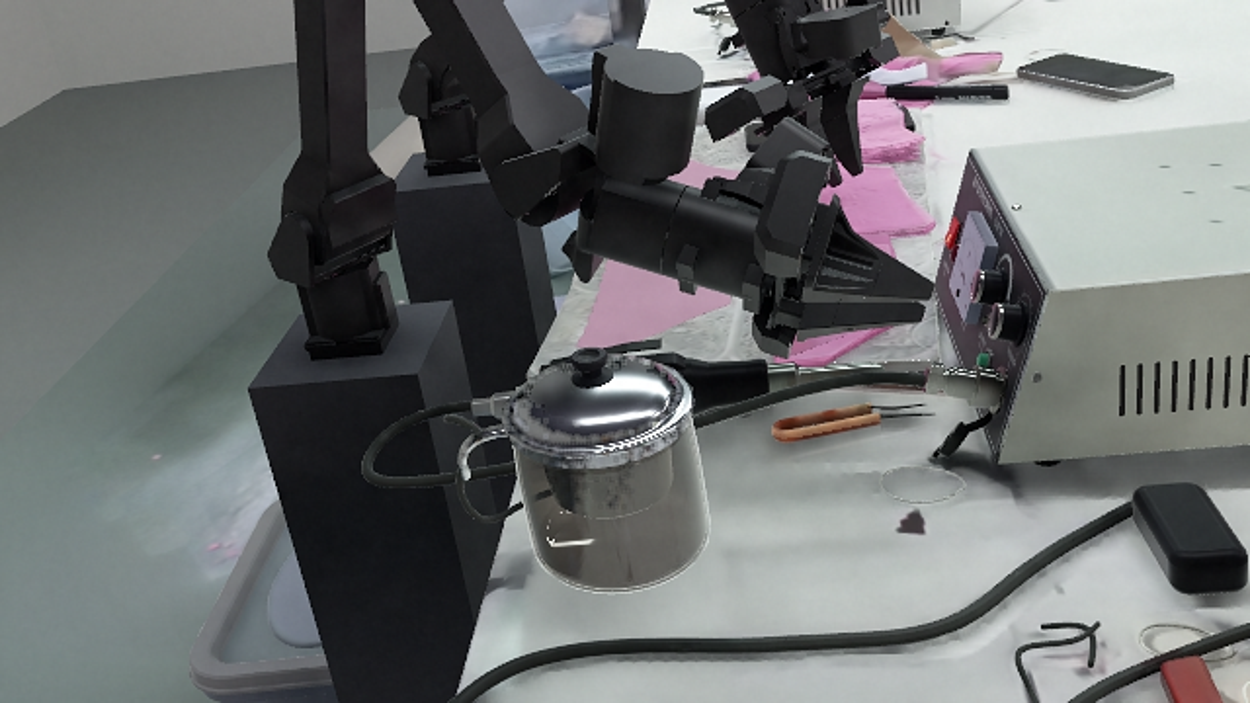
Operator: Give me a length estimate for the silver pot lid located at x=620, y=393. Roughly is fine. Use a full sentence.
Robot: The estimate for the length of the silver pot lid located at x=620, y=393 is 0.11m.
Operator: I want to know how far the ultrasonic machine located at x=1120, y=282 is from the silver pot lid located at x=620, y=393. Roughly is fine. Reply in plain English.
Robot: Straight-line distance, the ultrasonic machine located at x=1120, y=282 to the silver pot lid located at x=620, y=393: 0.28m.
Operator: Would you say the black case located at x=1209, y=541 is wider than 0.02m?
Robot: Yes
